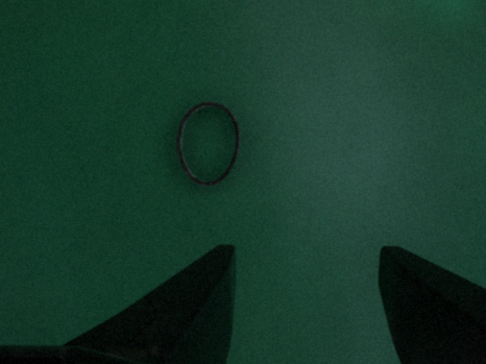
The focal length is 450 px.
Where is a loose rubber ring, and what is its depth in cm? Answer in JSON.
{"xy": [237, 133], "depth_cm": 15.7}
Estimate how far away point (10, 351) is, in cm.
3.4
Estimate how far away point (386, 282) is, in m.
0.100
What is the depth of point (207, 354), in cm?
7.6
